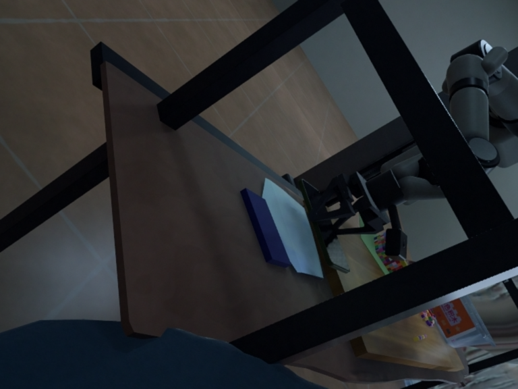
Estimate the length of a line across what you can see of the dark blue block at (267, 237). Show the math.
Physical span ≈ 12.0 cm
Edge pixels: (249, 189), (279, 266)
Apparent span = sqrt((279 - 249)^2 + (266 - 189)^2) = 83 px
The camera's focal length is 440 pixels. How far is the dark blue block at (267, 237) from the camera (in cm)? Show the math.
Distance from the camera = focal length * physical span / apparent span = 440 * 12.0 / 83 = 63.6 cm
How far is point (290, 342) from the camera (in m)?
0.350
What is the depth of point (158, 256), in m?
0.414
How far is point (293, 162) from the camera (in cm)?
273.7
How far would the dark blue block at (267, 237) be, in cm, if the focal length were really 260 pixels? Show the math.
Distance from the camera = focal length * physical span / apparent span = 260 * 12.0 / 83 = 37.6 cm
